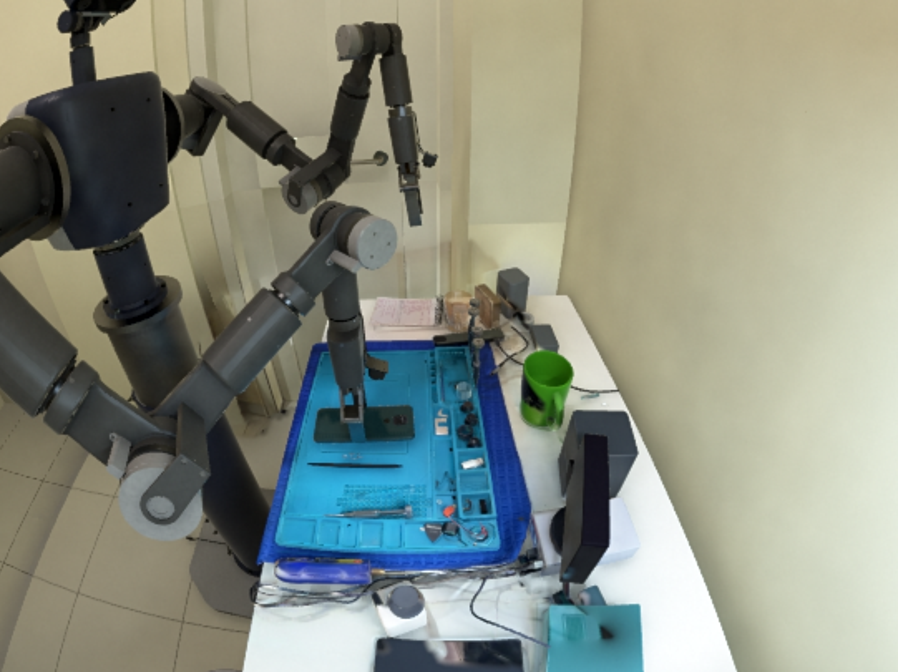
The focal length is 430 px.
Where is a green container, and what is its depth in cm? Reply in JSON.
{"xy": [548, 402], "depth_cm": 64.9}
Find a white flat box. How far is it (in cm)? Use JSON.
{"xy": [548, 564], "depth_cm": 43.3}
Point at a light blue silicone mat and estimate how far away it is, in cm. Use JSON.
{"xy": [341, 498], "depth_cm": 55.8}
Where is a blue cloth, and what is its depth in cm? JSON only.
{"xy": [512, 500], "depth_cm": 55.5}
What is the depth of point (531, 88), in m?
0.87
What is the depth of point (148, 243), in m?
1.23
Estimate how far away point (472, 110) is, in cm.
88.6
